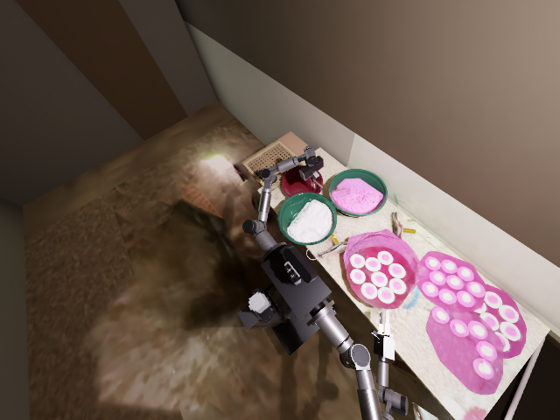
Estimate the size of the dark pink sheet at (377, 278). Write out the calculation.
Real size ≈ 35.2 cm
Edges: (364, 301), (394, 250)
Apparent size = √((394 - 364)² + (301 - 250)²) = 59 px
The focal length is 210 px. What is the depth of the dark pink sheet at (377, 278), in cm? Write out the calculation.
Depth = focal length × real size / apparent size = 210 × 35.2 / 59 = 125.3 cm
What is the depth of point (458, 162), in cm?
94.6
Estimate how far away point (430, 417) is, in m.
1.093
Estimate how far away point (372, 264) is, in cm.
119.6
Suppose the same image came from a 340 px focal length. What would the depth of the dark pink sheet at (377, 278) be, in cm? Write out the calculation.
Depth = focal length × real size / apparent size = 340 × 35.2 / 59 = 202.8 cm
